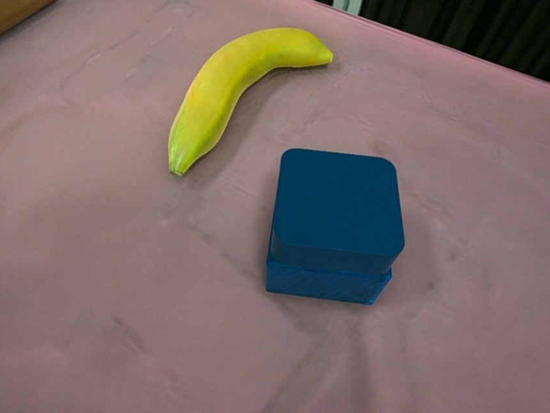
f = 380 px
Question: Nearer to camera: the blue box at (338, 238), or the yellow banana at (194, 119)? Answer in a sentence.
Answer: It looks like the blue box is nearer.

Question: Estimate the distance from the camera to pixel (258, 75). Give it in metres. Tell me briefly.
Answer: 0.323 metres or so.

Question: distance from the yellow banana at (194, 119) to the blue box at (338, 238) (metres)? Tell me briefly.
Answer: Roughly 0.139 metres in a straight line.

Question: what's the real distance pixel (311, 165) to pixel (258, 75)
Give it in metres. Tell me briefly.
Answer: About 0.148 metres, straight-line.

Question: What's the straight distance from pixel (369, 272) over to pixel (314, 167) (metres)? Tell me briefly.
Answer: Estimated: 0.063 metres.

